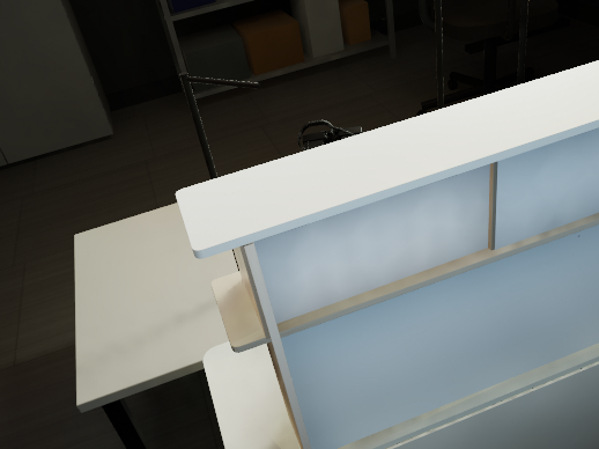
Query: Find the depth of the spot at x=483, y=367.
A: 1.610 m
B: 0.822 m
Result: B
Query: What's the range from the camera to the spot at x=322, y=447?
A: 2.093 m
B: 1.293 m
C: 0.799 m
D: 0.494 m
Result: C
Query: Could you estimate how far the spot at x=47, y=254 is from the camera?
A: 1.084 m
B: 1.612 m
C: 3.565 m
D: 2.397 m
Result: D
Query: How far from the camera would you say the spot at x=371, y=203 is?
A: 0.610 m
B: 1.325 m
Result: A
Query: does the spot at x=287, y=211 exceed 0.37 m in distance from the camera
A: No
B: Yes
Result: B
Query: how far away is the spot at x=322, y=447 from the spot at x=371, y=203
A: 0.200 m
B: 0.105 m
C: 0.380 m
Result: C
